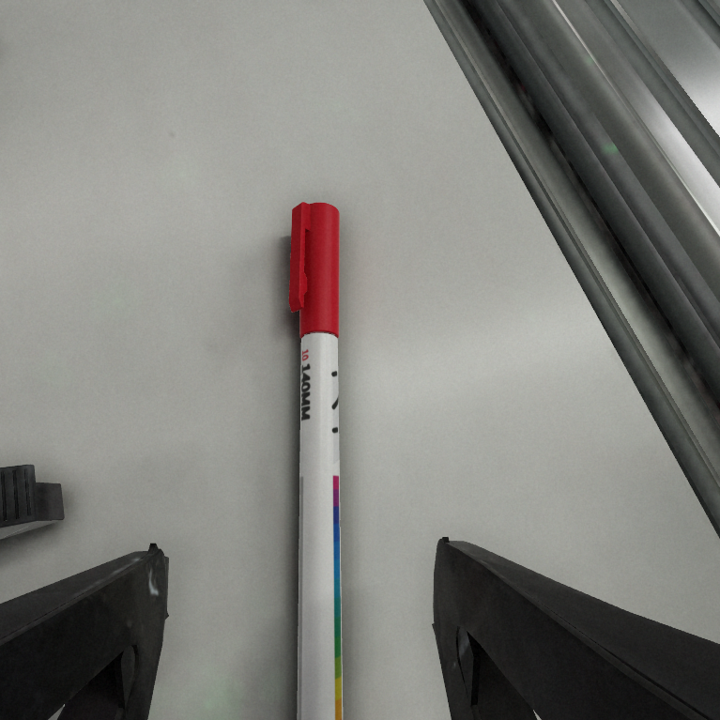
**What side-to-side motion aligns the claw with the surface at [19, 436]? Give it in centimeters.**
Left: 7.9 cm.

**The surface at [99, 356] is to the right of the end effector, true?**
No.

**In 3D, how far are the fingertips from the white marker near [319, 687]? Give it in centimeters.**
4.2 cm.

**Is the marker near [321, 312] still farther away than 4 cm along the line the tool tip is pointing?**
Yes.

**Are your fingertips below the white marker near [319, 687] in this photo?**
No.

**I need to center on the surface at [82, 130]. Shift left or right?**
Left.

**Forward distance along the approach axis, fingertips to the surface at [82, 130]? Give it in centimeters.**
10.4 cm.

